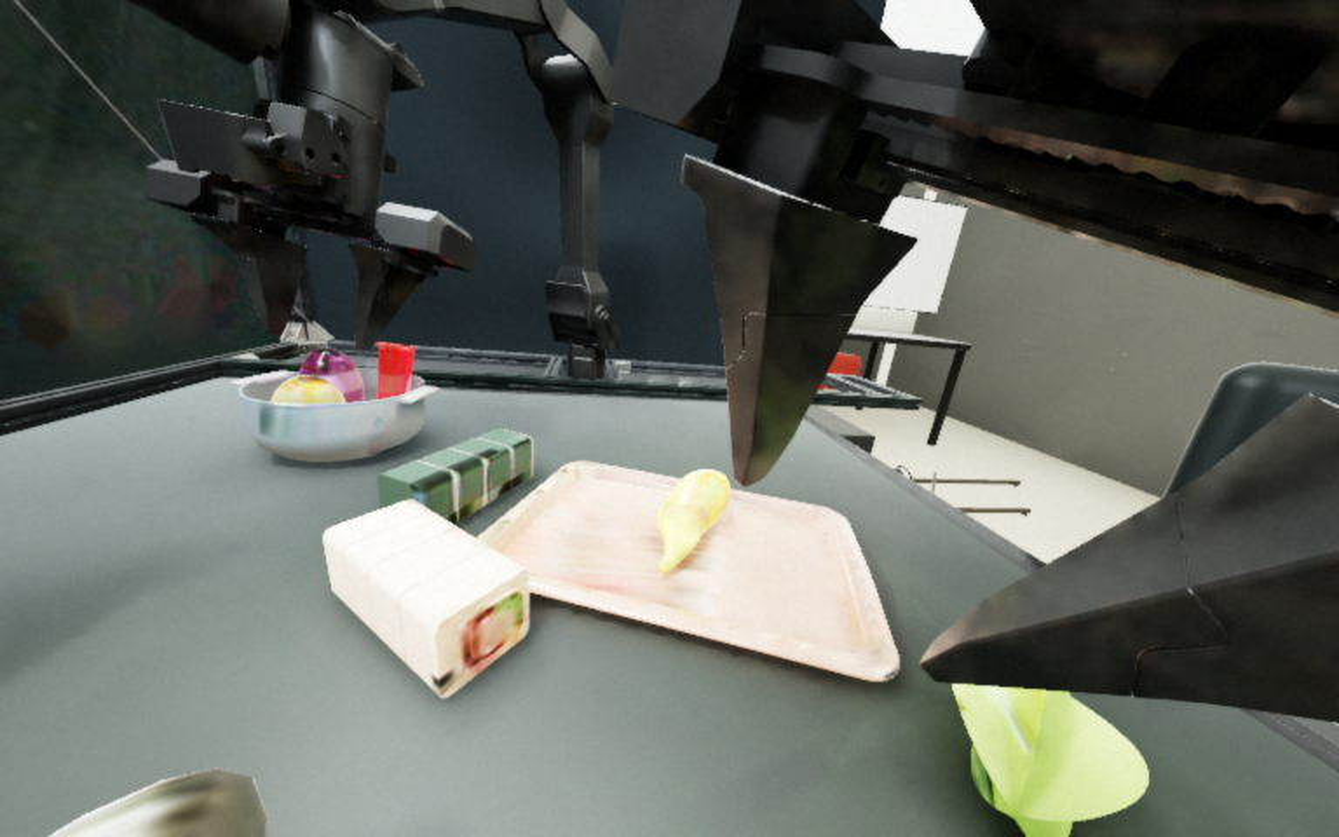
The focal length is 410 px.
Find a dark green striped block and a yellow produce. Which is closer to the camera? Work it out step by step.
Dark green striped block: pixel (441, 492), depth ≈ 24.0 cm
Yellow produce: pixel (712, 492), depth ≈ 26.6 cm
Depths: 24.0 < 26.6
Closer: dark green striped block
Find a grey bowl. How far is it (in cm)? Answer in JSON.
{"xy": [325, 435], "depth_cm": 29.3}
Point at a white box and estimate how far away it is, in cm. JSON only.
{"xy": [447, 609], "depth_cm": 14.8}
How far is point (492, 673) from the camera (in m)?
0.17
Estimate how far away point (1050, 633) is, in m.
0.06
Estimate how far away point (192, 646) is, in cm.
16.4
